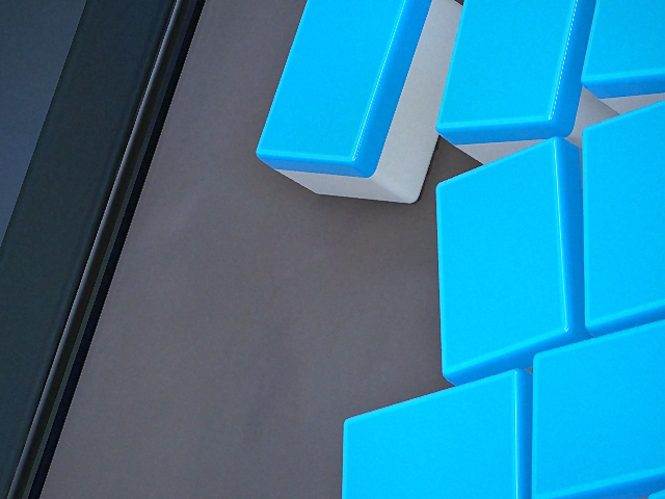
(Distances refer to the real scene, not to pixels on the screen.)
> Judging from the image, how far is the point at (564, 244) from the point at (641, 2)? Tell me briefly.
Best guess: 5.8 cm.
> Let me know the depth of the point at (641, 2). Tell me briefly.
58.4 cm.
> At what distance from the camera does the point at (462, 236) appear? Answer in a sentence.
The depth is 59.4 cm.
> How much distance separates the camera from the point at (448, 360)? Tell me briefly.
Estimated at 58.3 cm.
